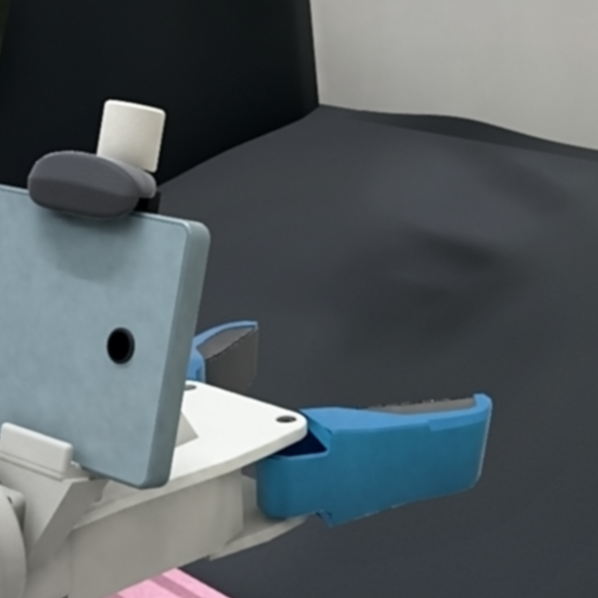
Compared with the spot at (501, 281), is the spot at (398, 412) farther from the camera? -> No
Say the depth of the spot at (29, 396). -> 0.367 meters
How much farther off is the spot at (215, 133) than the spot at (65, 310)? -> 1.080 meters
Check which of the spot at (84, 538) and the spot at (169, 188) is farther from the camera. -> The spot at (169, 188)
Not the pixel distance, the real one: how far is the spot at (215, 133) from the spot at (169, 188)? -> 0.118 meters
